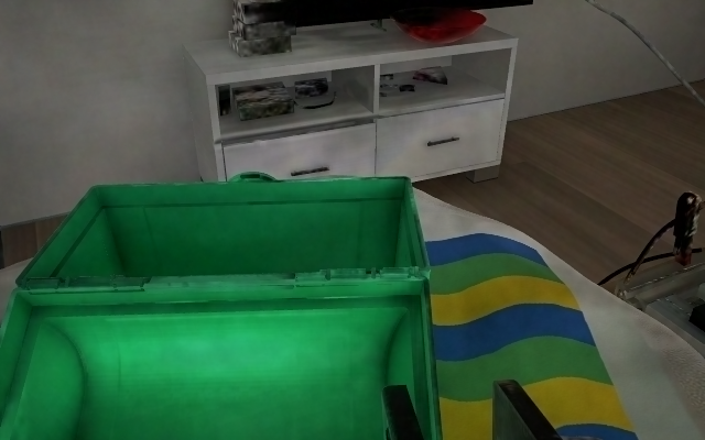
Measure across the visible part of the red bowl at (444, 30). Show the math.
Physical size ≈ 29.3 cm
Edge pixels: (395, 25), (482, 25)
Size in pixels = 482 - 395 = 87 px
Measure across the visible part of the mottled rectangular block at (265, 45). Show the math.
Physical size ≈ 21.4 cm
Edge pixels: (229, 43), (291, 48)
Size in pixels = sqrt((291 - 229)^2 + (48 - 43)^2) = 62 px
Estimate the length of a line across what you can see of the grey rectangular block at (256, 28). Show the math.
Physical size ≈ 20.9 cm
Edge pixels: (233, 27), (296, 32)
Size in pixels = sqrt((296 - 233)^2 + (32 - 27)^2) = 63 px
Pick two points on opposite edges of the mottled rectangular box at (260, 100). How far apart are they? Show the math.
Physical size ≈ 19.9 cm
Edge pixels: (234, 104), (290, 96)
Size in pixels = sqrt((290 - 234)^2 + (104 - 96)^2) = 57 px
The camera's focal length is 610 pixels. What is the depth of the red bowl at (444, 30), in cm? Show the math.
Depth = focal length * physical size / size in pixels = 610 * 29.3 / 87 = 205.4 cm
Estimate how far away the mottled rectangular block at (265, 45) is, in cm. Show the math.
Depth = focal length * physical size / size in pixels = 610 * 21.4 / 62 = 210.5 cm
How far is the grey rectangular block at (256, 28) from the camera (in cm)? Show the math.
Depth = focal length * physical size / size in pixels = 610 * 20.9 / 63 = 202.4 cm
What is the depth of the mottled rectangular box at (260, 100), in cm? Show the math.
Depth = focal length * physical size / size in pixels = 610 * 19.9 / 57 = 213.0 cm
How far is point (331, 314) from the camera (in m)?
0.208
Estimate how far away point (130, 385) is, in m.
0.218
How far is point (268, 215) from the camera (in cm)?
27.1
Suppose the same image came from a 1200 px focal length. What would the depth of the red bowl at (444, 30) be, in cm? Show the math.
Depth = focal length * physical size / size in pixels = 1200 * 29.3 / 87 = 404.1 cm
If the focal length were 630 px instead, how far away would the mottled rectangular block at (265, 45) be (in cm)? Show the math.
Depth = focal length * physical size / size in pixels = 630 * 21.4 / 62 = 217.5 cm
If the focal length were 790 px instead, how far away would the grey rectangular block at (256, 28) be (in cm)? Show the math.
Depth = focal length * physical size / size in pixels = 790 * 20.9 / 63 = 262.1 cm
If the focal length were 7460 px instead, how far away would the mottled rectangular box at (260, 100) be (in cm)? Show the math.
Depth = focal length * physical size / size in pixels = 7460 * 19.9 / 57 = 2604.5 cm
